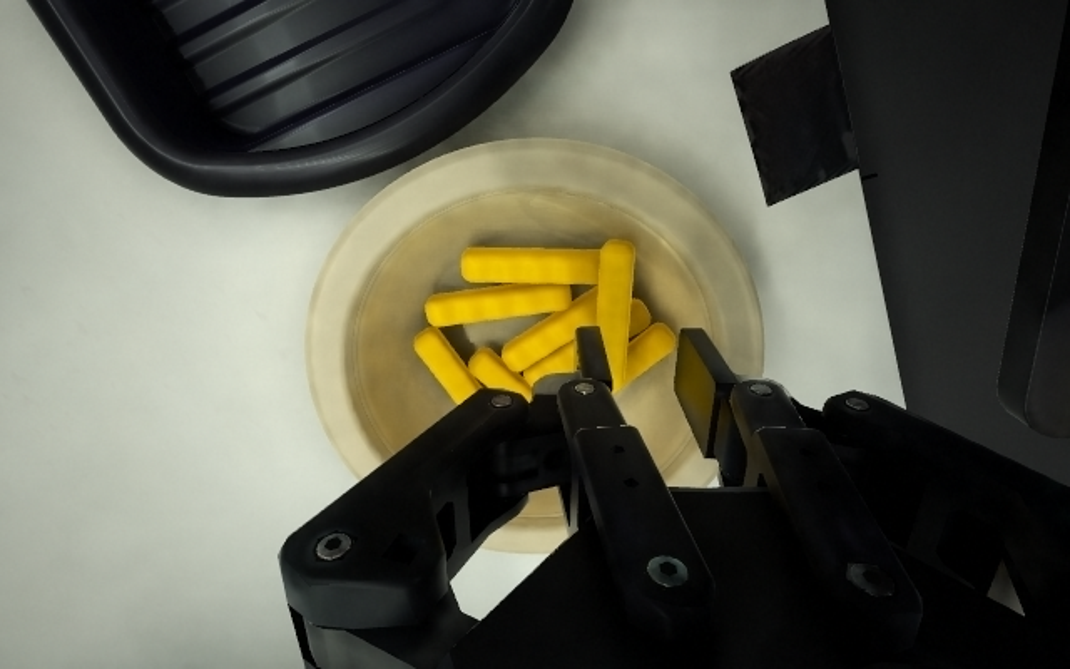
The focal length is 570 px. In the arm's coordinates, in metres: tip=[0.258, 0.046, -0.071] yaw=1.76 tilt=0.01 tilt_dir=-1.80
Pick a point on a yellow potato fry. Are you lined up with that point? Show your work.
Yellow potato fry: pixel (609, 318)
Where the gripper would land: (622, 325)
Gap right in the picture ~ -0.005 m
Gap up in the picture ~ 0.002 m
Picture right, in the arm's axes = (cos(yaw), sin(yaw)) = (cos(1.76), sin(1.76)) = (-0.188, 0.982)
Picture up, in the arm's axes = (-sin(yaw), cos(yaw)) = (-0.982, -0.188)
Move = gap right * picture right + gap up * picture up = -0.005 * (-0.188, 0.982) + 0.002 * (-0.982, -0.188) = (-0.001, -0.005) m
New position = tip + move = (0.258, 0.046) + (-0.001, -0.005) = (0.257, 0.041) m
Length of the move = sqrt((-0.001)**2 + (-0.005)**2) = 0.005 m
Lined up (within 0.02 m)? 0.005 < 0.02, so yes
